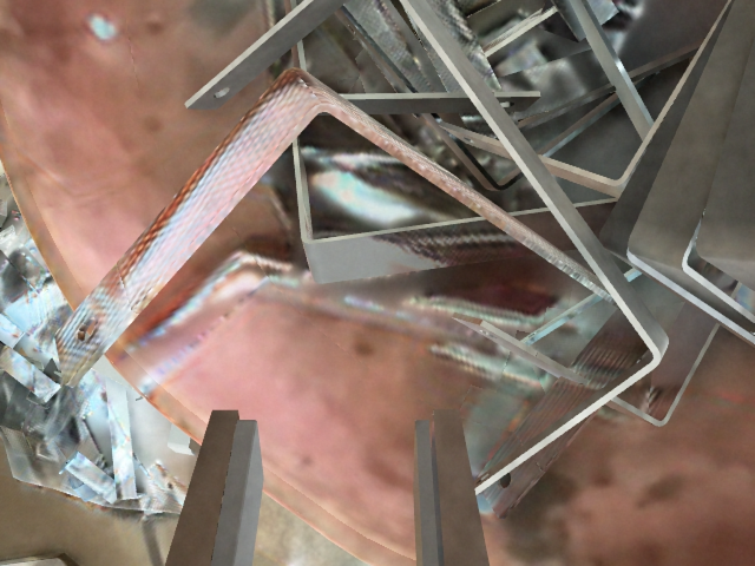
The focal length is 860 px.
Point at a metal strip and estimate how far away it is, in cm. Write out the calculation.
Position in the image: (96, 482)
Opposite edges: (64, 459), (115, 489)
Size in the image = √((115 - 64)² + (489 - 459)²) = 59 px
Real size ≈ 5.2 cm
Depth = focal length × real size / size in the image = 860 × 5.2 / 59 = 75.8 cm
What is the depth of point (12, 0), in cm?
28.9
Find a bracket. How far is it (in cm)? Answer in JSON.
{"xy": [617, 188], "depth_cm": 25.0}
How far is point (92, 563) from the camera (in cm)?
92.0
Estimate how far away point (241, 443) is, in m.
0.13
